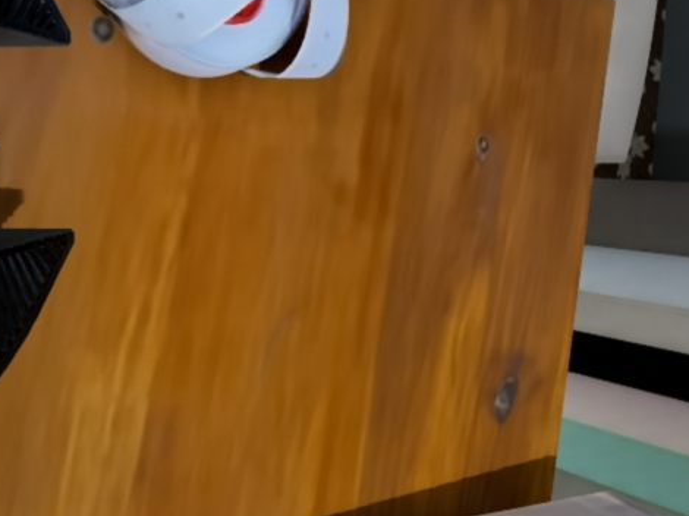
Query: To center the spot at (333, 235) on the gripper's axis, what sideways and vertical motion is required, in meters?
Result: right: 0.059 and down: 0.036
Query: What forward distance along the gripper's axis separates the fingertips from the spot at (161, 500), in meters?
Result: 0.080
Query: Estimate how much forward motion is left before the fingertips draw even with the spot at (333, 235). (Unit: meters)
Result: 0.131
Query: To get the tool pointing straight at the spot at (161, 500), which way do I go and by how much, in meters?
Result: right: 0.007 and down: 0.120
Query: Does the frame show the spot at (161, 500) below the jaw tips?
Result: yes
